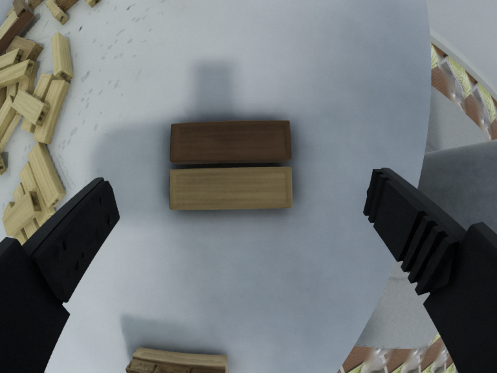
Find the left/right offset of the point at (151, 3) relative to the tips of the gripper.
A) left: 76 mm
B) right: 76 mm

A) left: 76 mm

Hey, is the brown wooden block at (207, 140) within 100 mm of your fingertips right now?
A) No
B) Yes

B) Yes

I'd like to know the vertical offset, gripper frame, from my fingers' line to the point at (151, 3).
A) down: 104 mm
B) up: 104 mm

B) up: 104 mm

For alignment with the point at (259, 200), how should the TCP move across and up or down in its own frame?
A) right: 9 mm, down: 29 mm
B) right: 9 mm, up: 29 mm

A) right: 9 mm, down: 29 mm

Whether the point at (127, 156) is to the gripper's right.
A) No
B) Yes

A) No

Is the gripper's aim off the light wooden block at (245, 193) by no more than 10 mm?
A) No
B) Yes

A) No

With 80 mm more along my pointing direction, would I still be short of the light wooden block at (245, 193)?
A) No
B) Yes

A) No

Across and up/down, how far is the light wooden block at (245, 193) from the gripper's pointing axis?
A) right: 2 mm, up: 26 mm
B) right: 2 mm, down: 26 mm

B) right: 2 mm, down: 26 mm

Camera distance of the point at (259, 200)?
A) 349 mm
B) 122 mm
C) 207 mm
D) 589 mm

B) 122 mm

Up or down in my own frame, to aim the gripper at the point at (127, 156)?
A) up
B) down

B) down

